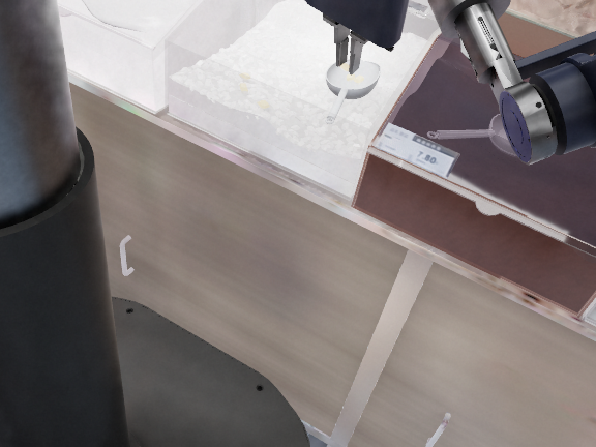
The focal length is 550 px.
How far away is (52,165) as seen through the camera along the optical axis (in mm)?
379

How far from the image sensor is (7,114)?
1.082 feet

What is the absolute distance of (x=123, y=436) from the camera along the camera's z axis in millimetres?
698

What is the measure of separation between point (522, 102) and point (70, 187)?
1.213 ft

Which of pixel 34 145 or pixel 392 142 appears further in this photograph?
pixel 392 142

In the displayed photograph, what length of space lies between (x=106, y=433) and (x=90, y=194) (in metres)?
0.330

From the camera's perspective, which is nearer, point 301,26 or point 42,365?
point 42,365

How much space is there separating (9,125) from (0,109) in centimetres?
1.3

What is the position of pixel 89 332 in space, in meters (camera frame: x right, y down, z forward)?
(-0.182, 0.096, 0.498)

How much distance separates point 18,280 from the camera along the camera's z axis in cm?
39.9

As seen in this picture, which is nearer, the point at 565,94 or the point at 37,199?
the point at 37,199

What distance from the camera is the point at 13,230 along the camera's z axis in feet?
1.222

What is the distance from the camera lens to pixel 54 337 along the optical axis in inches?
18.13

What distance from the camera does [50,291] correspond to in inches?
16.75

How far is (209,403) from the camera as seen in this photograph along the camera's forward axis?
922 millimetres

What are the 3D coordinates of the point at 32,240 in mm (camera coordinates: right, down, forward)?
(-178, 11, 384)

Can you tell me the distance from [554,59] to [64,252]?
450 millimetres
